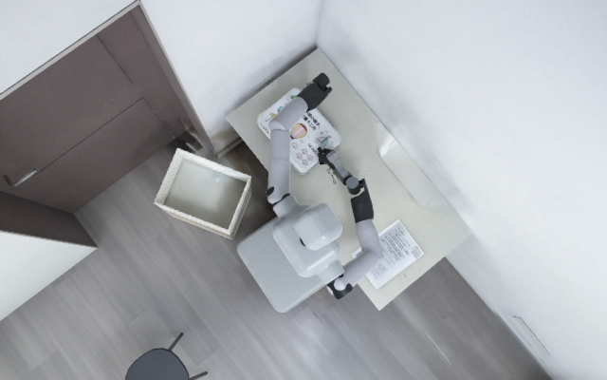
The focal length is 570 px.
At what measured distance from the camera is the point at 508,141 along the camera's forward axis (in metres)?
1.924

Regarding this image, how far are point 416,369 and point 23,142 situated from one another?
248.0 centimetres

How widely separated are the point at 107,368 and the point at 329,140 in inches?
75.34

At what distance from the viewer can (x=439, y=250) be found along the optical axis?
2807mm

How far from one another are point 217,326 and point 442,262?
142.5cm

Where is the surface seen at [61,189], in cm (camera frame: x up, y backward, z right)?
(0.3, -305.2, -128.6)

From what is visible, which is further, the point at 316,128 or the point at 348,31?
the point at 316,128

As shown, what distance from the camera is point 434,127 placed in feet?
7.776

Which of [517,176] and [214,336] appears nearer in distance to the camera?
[517,176]

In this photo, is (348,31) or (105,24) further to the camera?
(348,31)

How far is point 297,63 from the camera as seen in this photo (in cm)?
303.3

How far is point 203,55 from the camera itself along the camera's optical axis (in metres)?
2.150

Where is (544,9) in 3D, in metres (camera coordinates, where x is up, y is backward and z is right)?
(0.428, -1.363, 0.572)

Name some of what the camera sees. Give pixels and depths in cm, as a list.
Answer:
- stacking basket [182,192]: 307.4 cm

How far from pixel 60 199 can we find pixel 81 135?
0.669 meters

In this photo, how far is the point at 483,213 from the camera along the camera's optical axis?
2.540m

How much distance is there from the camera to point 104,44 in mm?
2146

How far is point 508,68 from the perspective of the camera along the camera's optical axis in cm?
164.9
